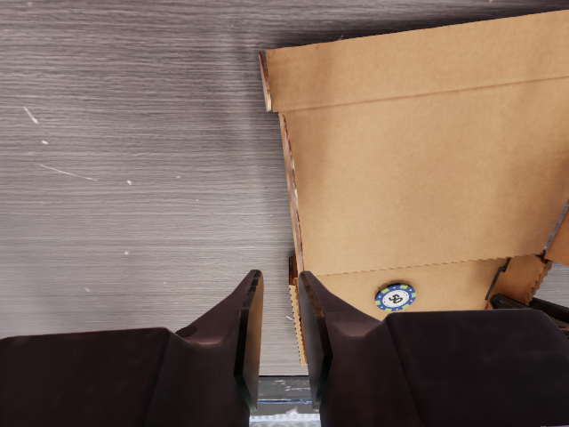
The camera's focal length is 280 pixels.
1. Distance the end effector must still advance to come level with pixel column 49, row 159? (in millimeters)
88mm.
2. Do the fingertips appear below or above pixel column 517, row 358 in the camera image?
Above.
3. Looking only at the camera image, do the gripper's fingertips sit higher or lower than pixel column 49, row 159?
Lower.
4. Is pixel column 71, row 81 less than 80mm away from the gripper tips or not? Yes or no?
No.
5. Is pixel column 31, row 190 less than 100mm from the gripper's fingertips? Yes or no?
No.
